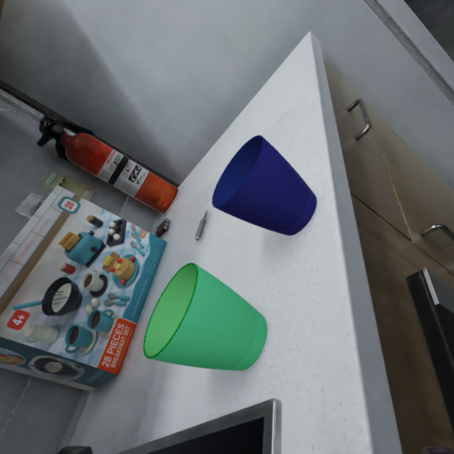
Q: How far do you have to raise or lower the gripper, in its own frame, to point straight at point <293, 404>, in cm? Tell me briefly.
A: Move the gripper 5 cm down.
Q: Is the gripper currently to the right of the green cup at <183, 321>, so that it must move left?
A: yes
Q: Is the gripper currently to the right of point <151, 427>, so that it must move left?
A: yes
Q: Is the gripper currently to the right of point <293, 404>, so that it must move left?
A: no
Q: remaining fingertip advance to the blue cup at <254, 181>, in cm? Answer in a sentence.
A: The forward offset of the blue cup at <254, 181> from the gripper's fingertips along the gripper's axis is 17 cm.
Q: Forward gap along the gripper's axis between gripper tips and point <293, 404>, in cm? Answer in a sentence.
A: The axial distance from the jaws to point <293, 404> is 12 cm.
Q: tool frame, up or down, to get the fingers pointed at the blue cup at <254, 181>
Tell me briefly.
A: Go up.
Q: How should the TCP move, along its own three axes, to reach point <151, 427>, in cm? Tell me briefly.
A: You'd move 12 cm left, 15 cm down and 26 cm forward.
